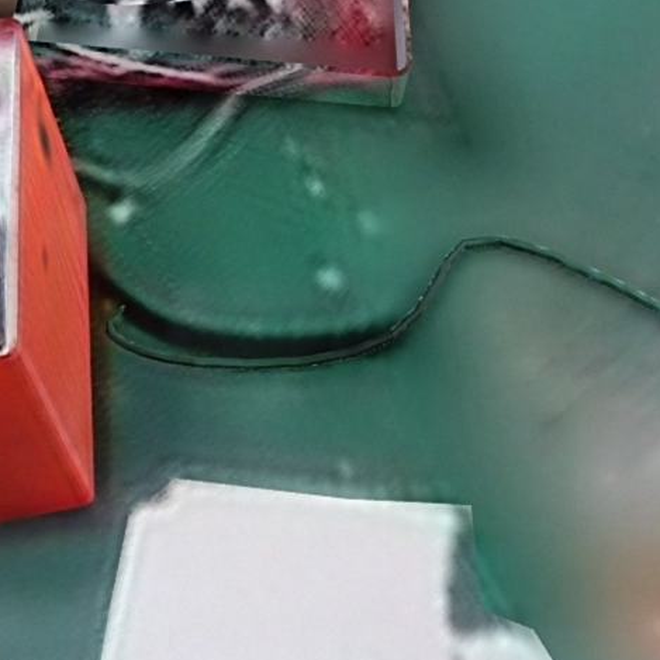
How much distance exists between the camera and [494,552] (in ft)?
1.37

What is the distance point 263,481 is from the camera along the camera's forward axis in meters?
0.43

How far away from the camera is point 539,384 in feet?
1.50

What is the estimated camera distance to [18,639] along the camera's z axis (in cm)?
40.1

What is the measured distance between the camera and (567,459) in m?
0.44

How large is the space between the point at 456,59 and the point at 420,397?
0.18 m

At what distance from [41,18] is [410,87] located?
0.581 feet

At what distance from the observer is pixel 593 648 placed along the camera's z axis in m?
0.40

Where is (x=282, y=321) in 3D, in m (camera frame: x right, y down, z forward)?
(-0.019, -0.003, 0.474)

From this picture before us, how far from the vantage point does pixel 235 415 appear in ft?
1.48

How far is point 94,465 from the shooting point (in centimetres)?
43.9

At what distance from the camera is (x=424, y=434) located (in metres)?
0.44

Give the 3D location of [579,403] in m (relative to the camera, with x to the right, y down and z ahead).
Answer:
(0.092, 0.027, 0.451)

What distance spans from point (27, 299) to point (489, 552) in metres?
0.18

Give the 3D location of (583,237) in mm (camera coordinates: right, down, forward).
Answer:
(103, -37, 496)
